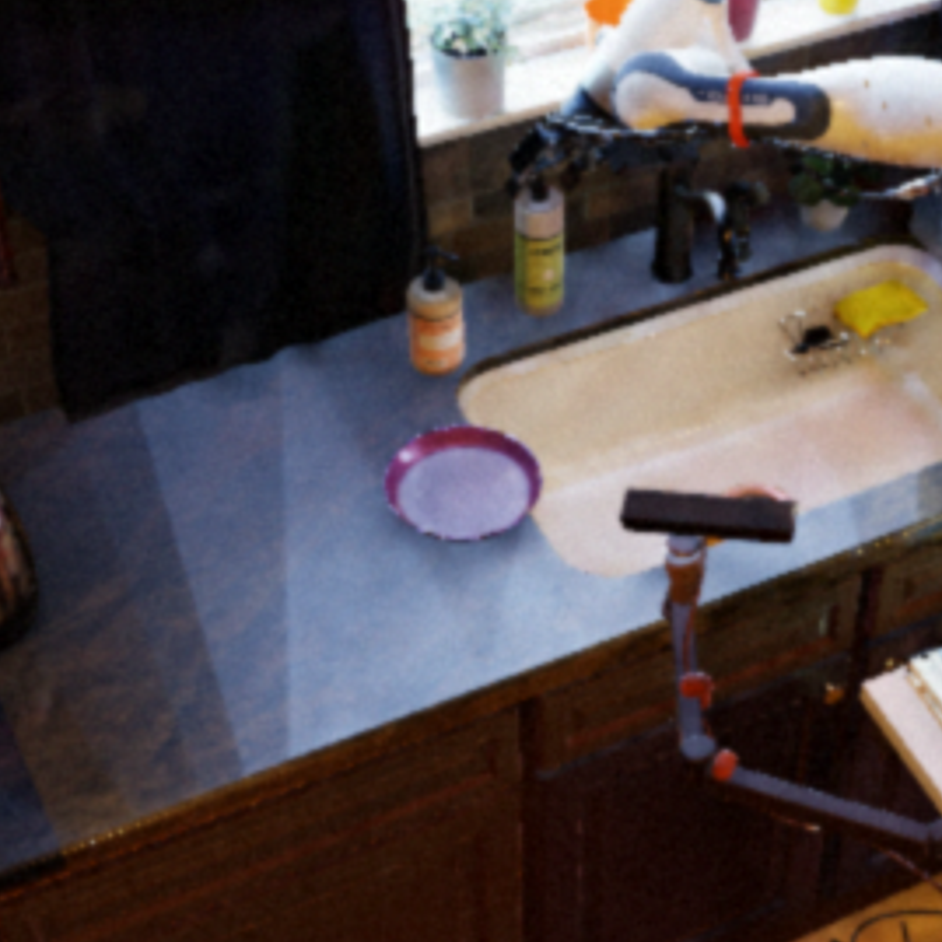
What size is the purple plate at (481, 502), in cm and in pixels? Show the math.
Physical size ~ 18.6 cm
Edges: (385, 485), (542, 485)
Apparent size = 542 - 385 = 157 px
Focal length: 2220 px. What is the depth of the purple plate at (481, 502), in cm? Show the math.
Depth = focal length * physical size / apparent size = 2220 * 18.6 / 157 = 263.0 cm
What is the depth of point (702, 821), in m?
2.846
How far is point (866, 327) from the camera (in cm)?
300.3
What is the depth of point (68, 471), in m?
2.620
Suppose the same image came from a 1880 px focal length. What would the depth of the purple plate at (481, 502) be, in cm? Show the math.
Depth = focal length * physical size / apparent size = 1880 * 18.6 / 157 = 222.7 cm
